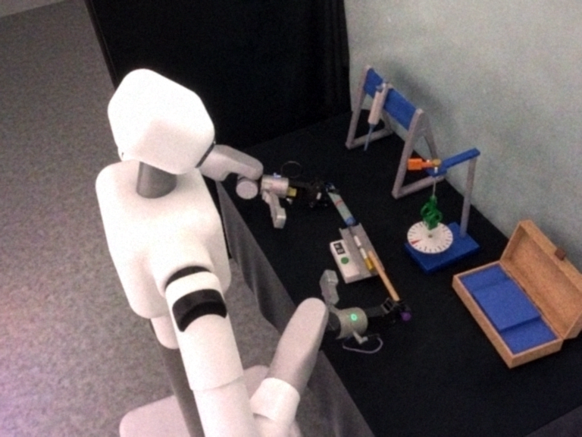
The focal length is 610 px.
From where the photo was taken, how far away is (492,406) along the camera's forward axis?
1.290 metres

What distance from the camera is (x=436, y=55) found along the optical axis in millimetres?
1633

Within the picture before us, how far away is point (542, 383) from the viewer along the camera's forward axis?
131.6 centimetres

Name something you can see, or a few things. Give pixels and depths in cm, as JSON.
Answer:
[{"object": "rod", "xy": [395, 298], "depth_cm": 141.4}, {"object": "dial", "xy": [414, 237], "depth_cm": 156.0}, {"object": "clear tube", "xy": [343, 212], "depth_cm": 167.7}, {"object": "case", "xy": [539, 277], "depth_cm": 143.5}, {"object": "stand", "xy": [463, 240], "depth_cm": 160.7}]

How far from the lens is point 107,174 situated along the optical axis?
114.1 cm

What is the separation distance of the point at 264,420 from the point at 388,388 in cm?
40.9

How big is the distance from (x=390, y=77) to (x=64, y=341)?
1.637 m

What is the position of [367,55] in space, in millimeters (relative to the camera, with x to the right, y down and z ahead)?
(252, -539, 2002)

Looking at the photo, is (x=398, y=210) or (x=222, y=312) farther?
(x=398, y=210)

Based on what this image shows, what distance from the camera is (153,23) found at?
189.3 cm

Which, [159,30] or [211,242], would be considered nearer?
[211,242]

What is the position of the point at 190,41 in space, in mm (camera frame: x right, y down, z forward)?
(-329, -580, 1985)

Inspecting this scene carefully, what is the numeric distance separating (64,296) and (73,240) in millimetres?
340

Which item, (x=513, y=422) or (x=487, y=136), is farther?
(x=487, y=136)

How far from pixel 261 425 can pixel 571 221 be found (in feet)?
2.801

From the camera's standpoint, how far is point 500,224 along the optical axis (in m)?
1.660

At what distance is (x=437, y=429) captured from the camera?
4.150 ft

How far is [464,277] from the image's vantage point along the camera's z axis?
1.500 metres
